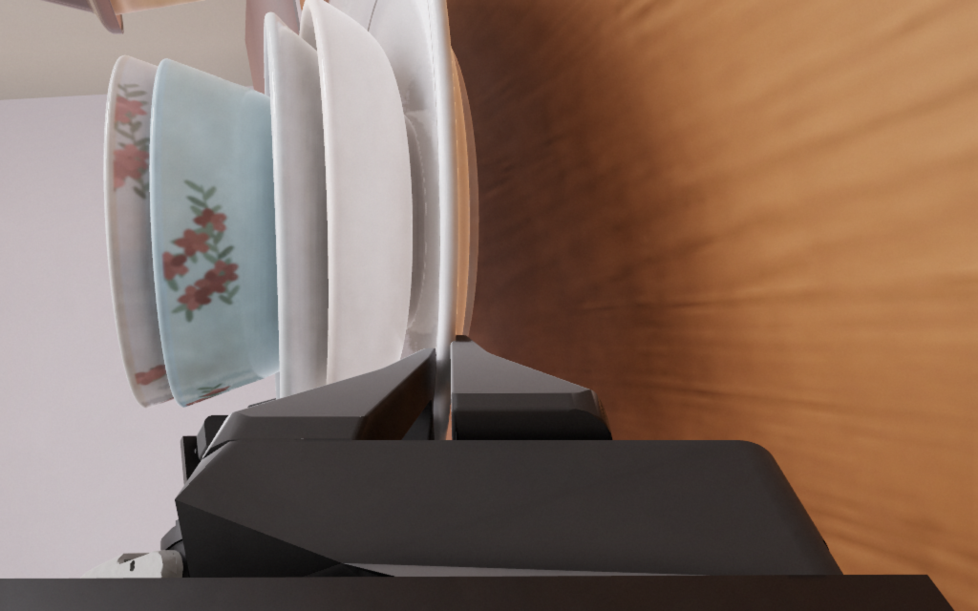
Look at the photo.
Q1. Which side would I find the white dish at pixel (363, 184) on relative to my fingers, left or right?
A1. Left.

Q2. Point the gripper at the white dish at pixel (363, 184): going by the camera picture, up or down?
A2. Up.

Q3. What's the forward offset of the white dish at pixel (363, 184) from the fingertips along the tool axis?
A3. 3.6 cm.

